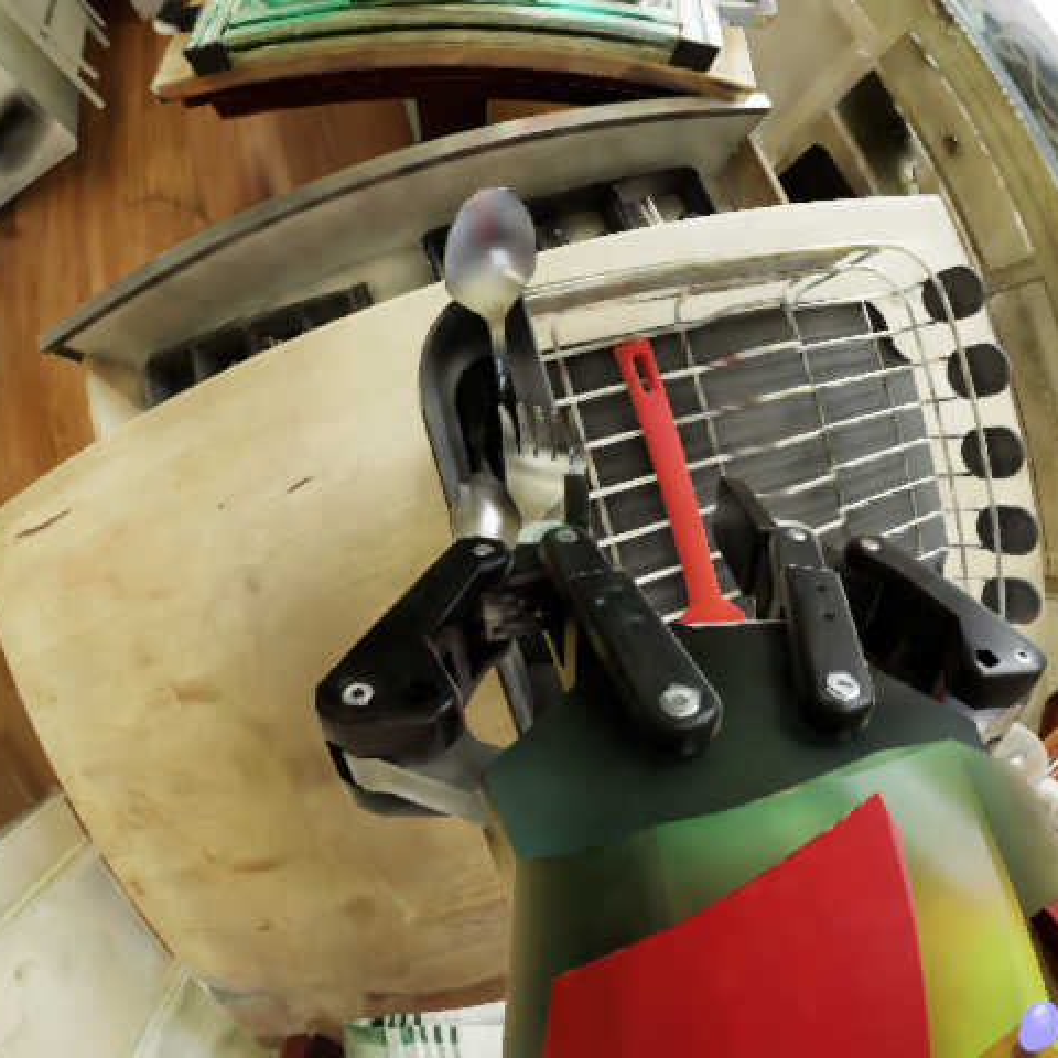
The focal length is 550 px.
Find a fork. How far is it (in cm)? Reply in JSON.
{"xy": [523, 479], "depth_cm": 22.8}
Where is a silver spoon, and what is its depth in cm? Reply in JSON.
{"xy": [492, 250], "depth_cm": 21.1}
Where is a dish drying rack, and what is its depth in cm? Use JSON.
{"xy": [948, 305], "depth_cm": 30.1}
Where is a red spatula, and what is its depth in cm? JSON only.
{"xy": [717, 607], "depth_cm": 35.0}
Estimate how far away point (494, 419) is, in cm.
32.6
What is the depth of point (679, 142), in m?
0.49
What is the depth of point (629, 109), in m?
0.41
